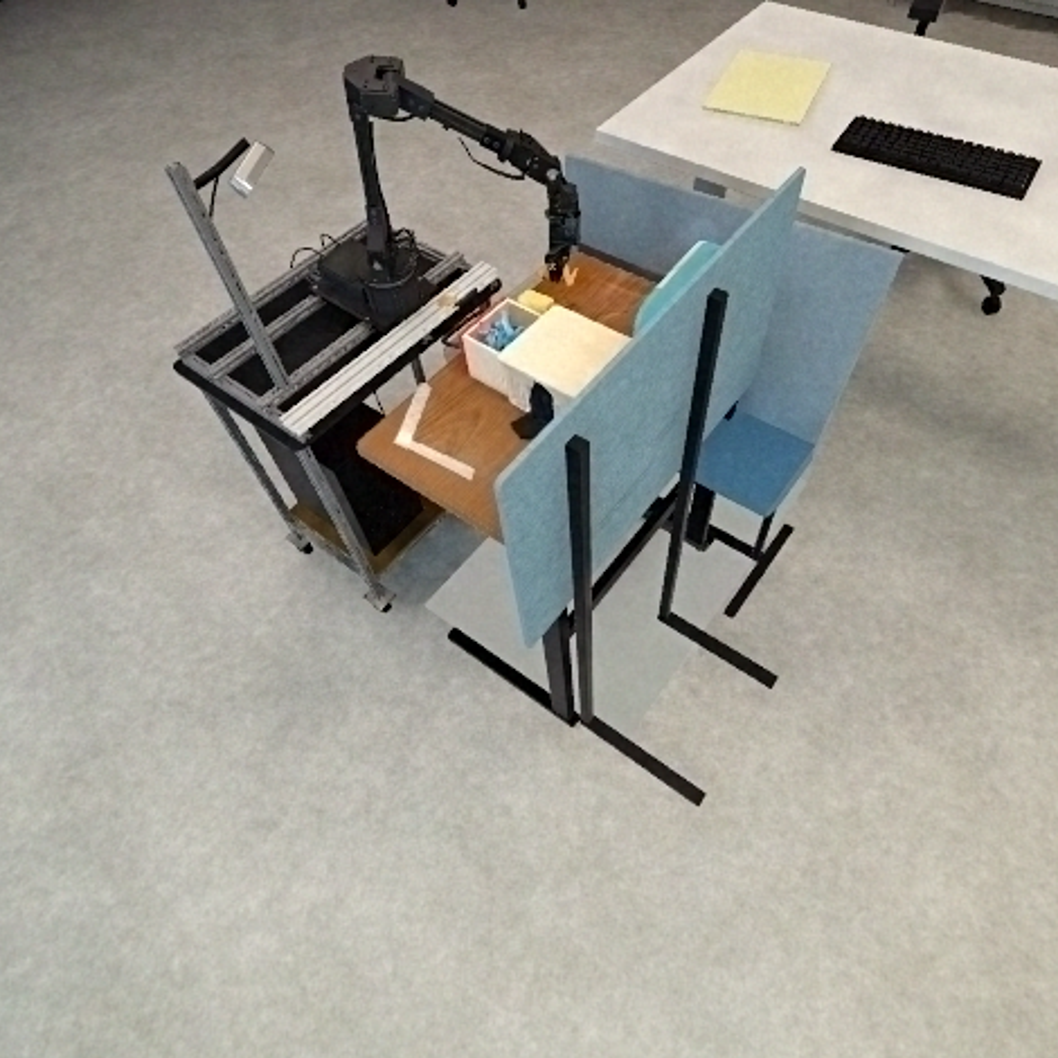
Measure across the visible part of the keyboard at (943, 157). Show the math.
True size: about 35.4 cm
Opposite edges: (843, 132), (1032, 180)
Size in pixels = sqrt((1032 - 843)^2 + (180 - 132)^2) = 195 px
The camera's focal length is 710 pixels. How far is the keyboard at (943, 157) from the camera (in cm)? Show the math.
Distance from the camera = focal length * true size / size in pixels = 710 * 35.4 / 195 = 128.9 cm
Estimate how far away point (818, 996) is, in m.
1.24
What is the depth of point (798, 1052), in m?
1.19
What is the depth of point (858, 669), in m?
1.56
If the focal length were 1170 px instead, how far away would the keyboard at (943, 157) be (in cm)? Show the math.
Distance from the camera = focal length * true size / size in pixels = 1170 * 35.4 / 195 = 212.4 cm
